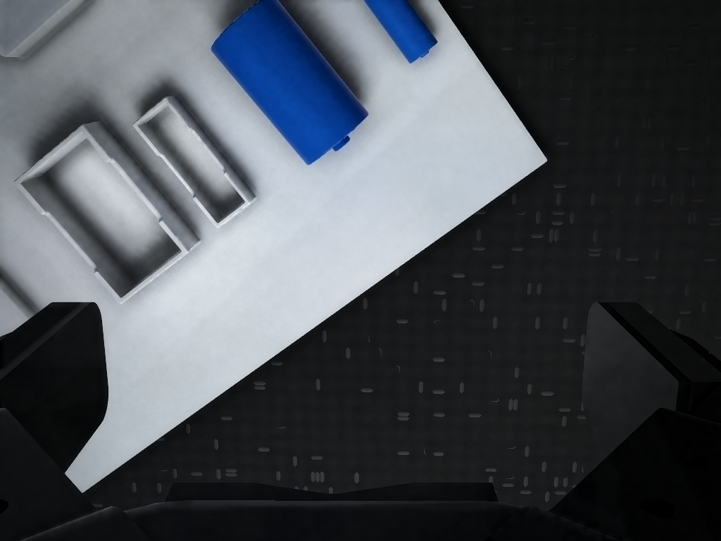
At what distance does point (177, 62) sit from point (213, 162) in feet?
0.142

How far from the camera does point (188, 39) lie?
0.306m

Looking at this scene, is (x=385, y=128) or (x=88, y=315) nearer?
(x=88, y=315)

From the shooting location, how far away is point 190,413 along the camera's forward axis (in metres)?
0.352

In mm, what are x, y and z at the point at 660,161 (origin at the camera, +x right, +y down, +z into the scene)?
(130, -47, 323)

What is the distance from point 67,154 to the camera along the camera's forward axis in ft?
1.049

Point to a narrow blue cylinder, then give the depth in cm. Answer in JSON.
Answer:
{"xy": [391, 18], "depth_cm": 29.0}

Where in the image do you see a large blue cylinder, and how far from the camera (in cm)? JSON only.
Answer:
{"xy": [284, 92], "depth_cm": 28.0}

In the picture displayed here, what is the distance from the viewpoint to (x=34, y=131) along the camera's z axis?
12.51 inches

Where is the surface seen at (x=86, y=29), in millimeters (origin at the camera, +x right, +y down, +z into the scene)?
(-113, -99, 306)

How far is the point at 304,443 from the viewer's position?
0.363 metres

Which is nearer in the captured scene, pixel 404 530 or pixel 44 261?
pixel 404 530

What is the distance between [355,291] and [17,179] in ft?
0.488

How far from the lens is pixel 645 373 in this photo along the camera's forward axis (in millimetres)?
104

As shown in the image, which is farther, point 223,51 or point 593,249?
point 593,249

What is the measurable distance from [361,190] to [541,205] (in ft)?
0.263

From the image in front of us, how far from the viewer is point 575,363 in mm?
349

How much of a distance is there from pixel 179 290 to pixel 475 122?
0.493 ft

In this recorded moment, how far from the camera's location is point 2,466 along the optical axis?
0.061m
